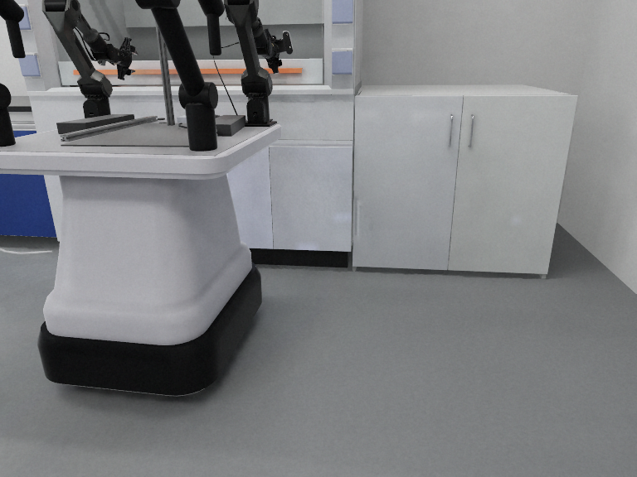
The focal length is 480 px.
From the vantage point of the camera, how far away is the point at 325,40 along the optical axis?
202.4 centimetres

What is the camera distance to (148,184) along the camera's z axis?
1.330 metres

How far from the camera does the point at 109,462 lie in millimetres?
1242

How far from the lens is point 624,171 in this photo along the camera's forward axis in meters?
2.217

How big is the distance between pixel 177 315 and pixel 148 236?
23.7 cm

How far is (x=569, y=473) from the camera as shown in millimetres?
1195

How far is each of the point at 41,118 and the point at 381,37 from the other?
183.0 centimetres

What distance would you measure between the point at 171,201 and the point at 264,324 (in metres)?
0.716

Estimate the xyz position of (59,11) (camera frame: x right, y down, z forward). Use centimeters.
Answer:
(-82.1, -72.1, 152.5)

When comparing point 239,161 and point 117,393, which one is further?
point 117,393

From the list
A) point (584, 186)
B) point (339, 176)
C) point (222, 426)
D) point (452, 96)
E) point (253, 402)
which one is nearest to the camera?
point (222, 426)

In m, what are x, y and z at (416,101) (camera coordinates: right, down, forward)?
(0.414, -0.578, 2.027)

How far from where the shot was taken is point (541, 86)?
2.741m

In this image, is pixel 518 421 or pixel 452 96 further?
pixel 452 96

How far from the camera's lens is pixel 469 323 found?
1.875 m

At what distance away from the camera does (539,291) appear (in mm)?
2128

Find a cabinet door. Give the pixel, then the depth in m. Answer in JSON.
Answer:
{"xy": [313, 176], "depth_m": 2.182}

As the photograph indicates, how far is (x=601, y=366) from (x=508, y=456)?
0.594m
